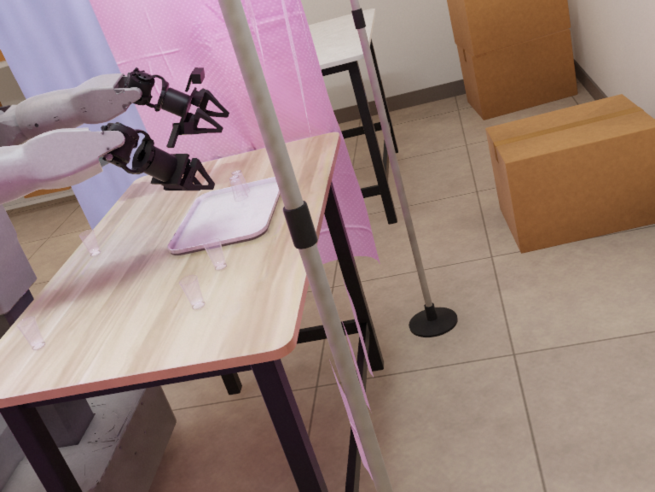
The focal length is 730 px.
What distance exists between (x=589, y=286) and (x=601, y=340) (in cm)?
29.1

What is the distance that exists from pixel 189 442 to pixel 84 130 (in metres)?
1.149

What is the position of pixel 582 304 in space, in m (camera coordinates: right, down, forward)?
(0.785, 0.180, 2.259)

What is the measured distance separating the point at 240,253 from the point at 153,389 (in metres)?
0.810

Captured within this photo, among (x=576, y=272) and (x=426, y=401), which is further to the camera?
(x=576, y=272)

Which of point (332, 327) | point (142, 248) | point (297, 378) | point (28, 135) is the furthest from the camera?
point (297, 378)

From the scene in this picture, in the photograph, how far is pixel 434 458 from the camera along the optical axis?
72.89 inches

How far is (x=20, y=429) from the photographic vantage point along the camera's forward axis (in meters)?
1.290

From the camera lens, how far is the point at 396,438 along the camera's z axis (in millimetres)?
1953

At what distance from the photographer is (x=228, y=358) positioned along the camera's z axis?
43.88 inches

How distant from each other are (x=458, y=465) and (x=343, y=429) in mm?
367

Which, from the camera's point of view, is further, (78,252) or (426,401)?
(426,401)

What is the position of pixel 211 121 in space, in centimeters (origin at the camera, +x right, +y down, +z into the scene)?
(-27.9, -29.7, 175.5)

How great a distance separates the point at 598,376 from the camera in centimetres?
195.6

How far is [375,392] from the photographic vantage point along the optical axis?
214.9 centimetres

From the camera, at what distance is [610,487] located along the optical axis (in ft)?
5.344

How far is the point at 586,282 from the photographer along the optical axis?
235.8cm

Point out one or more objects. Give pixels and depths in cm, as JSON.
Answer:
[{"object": "white serving tray", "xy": [221, 211], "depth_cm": 167.6}, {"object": "clear shot glass", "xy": [32, 339], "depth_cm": 130.1}]
